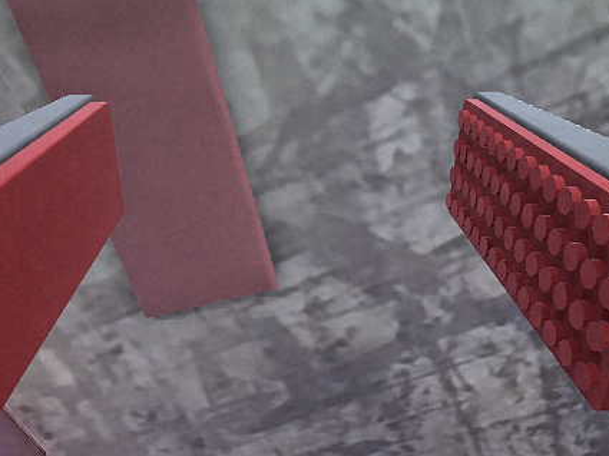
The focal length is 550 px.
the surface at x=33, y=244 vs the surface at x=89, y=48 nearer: The surface at x=33, y=244
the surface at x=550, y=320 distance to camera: 0.066m
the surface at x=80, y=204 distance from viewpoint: 0.081m
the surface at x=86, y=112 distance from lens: 0.088m
